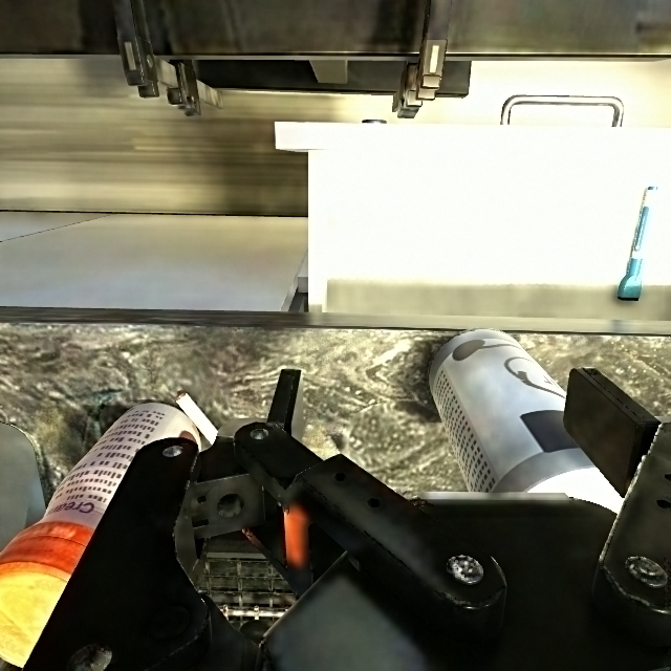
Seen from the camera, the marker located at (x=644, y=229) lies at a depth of five hundred four millimetres.
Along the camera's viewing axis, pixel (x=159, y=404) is three hundred eighty-two millimetres out.
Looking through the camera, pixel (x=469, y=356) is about three hundred twenty-three millimetres away.
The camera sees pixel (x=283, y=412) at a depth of one hundred twenty-five millimetres.
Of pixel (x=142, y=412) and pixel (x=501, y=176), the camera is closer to pixel (x=142, y=412).
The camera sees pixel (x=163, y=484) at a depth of ninety-four millimetres.
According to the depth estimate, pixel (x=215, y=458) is one hundred twelve millimetres from the camera.
